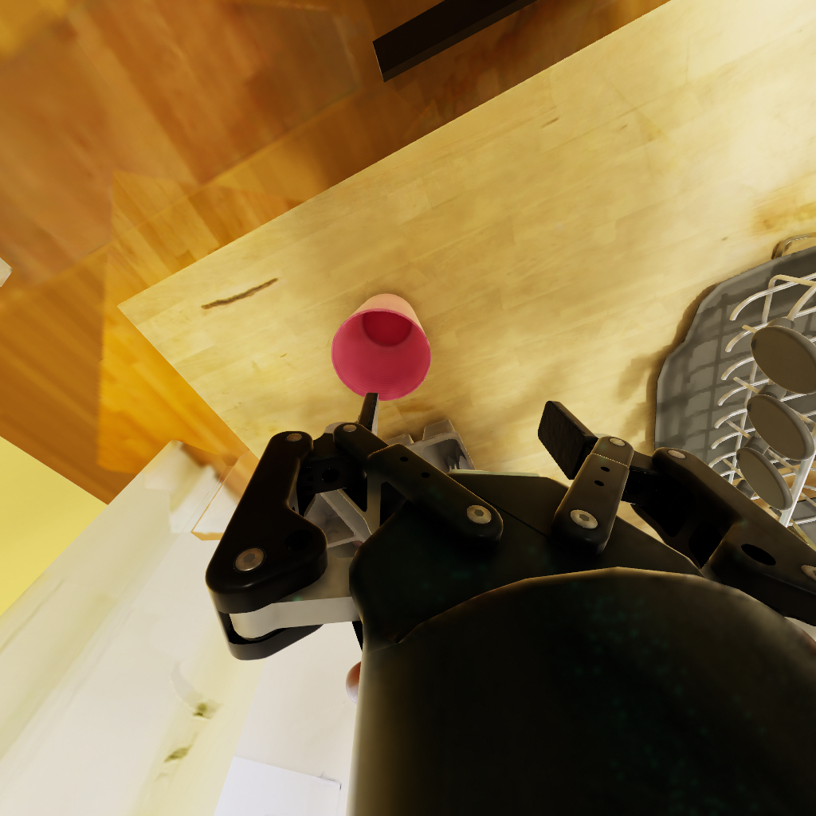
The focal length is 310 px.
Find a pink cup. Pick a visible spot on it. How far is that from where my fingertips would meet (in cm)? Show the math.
Where the fingertips would meet: pixel (457, 402), depth ≈ 17.2 cm
Pink cup: pixel (362, 346), depth ≈ 29.9 cm
Forward = object depth - fingertip depth = 29.9 - 17.2 = 12.7 cm
Right of the fingertips ≈ -7.0 cm
Down from the fingertips ≈ -5.6 cm
Distance = √(forward² + right² + down²) = √(12.7² + (-7.0)² + (-5.6)²) = 15.5 cm
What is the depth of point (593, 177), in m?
0.243
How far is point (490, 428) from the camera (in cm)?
38.1
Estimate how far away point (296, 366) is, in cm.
33.5
